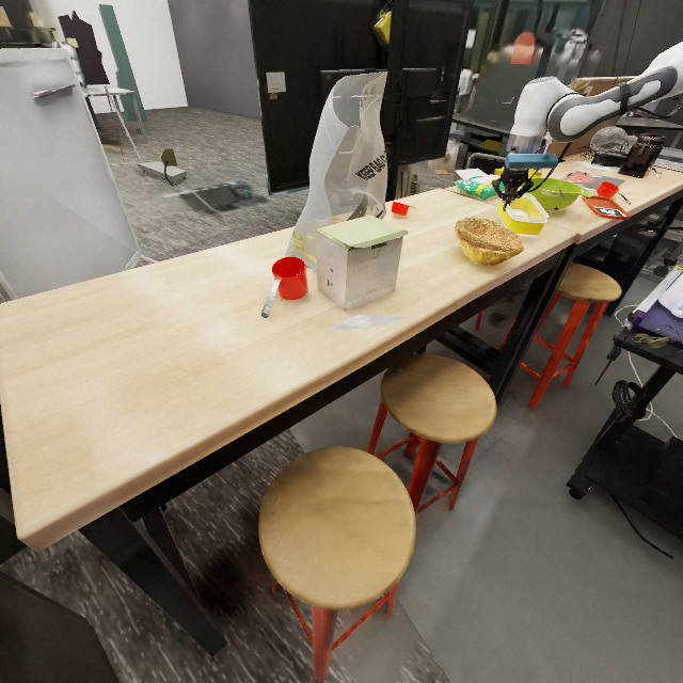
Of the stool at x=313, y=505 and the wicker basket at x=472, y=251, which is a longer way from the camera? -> The wicker basket is the farther one.
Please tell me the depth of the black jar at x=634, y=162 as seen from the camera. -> About 1.74 metres from the camera.
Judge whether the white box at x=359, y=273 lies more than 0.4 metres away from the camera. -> yes
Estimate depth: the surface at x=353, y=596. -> 0.65 metres.
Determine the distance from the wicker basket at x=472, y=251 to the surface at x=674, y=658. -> ~1.43 metres
